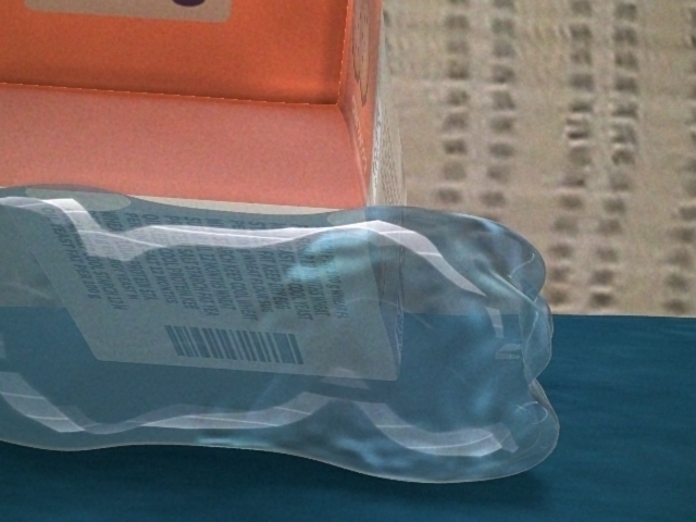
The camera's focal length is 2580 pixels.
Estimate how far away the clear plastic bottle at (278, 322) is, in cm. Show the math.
Physical span ≈ 5.3 cm
Edge pixels: (270, 451), (286, 214)
Apparent span = √((286 - 270)² + (451 - 214)²) = 238 px
Depth = focal length · physical span / apparent span = 2580 · 5.3 / 238 = 57.5 cm
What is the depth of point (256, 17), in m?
0.53
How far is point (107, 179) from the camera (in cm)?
58.3
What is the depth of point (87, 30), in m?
0.53
